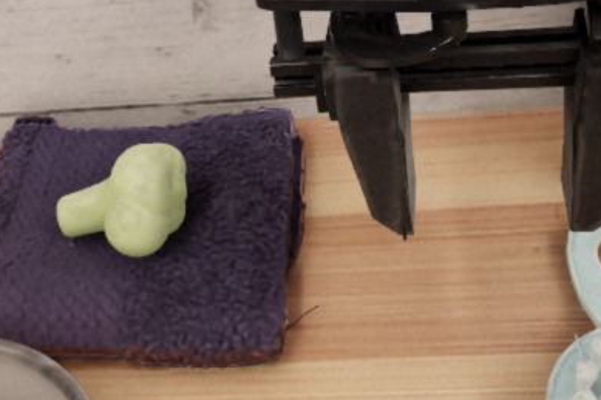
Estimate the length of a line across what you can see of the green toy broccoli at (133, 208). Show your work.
Real size ~ 2.6 cm
Opposite edges: (109, 176), (160, 245)
Size in the image = sqrt((160 - 109)**2 + (245 - 176)**2) = 86 px
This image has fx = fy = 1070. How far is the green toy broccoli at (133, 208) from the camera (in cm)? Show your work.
Depth = focal length * real size / size in the image = 1070 * 2.6 / 86 = 32.3 cm
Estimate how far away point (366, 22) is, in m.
0.243
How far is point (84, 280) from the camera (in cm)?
32.3
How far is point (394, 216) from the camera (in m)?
0.260
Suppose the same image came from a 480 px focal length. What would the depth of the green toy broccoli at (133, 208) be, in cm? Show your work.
Depth = focal length * real size / size in the image = 480 * 2.6 / 86 = 14.5 cm
